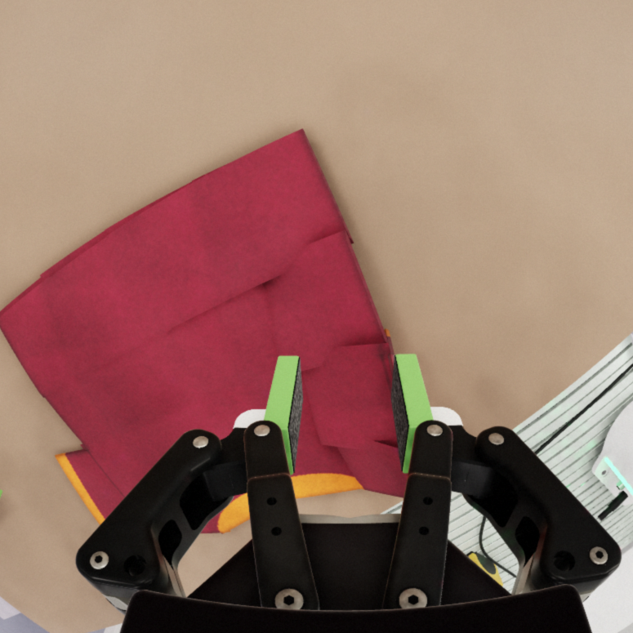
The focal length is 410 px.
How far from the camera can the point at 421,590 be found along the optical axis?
0.07 metres

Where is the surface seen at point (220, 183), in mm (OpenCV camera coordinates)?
(-60, -83, 239)

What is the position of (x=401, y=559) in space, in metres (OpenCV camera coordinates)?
(0.018, 0.052, 0.075)

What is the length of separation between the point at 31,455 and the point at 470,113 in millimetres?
492

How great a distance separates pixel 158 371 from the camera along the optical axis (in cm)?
28.5

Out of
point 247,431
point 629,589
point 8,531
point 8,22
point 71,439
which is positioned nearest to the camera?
point 247,431

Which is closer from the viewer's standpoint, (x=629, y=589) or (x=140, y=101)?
(x=140, y=101)

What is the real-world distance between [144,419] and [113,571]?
24.8 centimetres

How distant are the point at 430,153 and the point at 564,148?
10.6cm

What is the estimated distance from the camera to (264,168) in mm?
236

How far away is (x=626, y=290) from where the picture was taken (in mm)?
271

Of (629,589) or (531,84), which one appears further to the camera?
(629,589)

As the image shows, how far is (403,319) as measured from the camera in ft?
0.92

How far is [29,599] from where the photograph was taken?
0.43 metres

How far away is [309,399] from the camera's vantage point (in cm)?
29.2

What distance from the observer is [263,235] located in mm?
249

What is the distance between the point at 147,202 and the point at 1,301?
170 millimetres

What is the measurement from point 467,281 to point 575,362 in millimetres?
130

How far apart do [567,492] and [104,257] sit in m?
0.28

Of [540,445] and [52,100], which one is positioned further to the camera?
[540,445]

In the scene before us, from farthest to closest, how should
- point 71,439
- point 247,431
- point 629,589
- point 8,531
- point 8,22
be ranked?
point 629,589 > point 8,531 > point 71,439 > point 8,22 > point 247,431

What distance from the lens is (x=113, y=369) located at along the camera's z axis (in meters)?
0.28

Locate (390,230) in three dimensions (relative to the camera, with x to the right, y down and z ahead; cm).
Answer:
(4.9, -5.7, 26.1)
